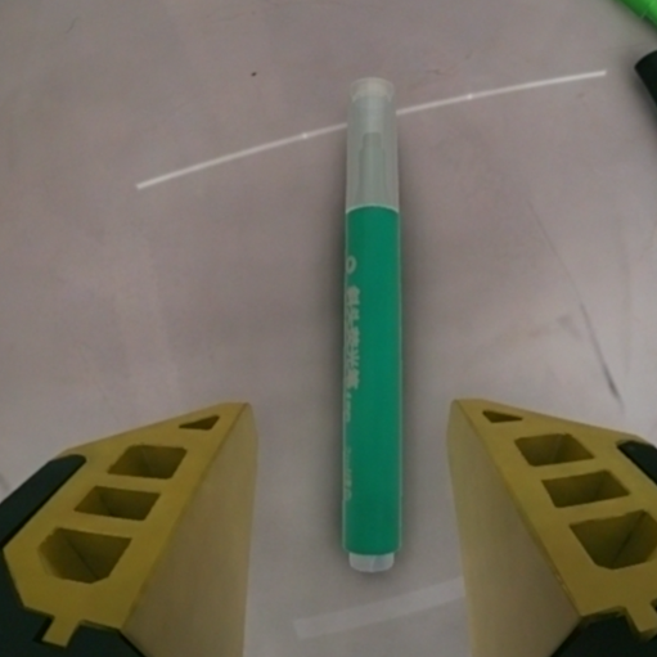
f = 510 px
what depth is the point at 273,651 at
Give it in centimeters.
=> 14 centimeters.
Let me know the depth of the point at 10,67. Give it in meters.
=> 0.16 meters.
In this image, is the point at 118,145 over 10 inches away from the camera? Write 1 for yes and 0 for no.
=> 0
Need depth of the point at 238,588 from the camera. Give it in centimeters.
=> 8 centimeters.
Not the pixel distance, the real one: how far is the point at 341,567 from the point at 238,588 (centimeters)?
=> 6 centimeters.
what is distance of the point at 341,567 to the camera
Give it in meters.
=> 0.14 meters.
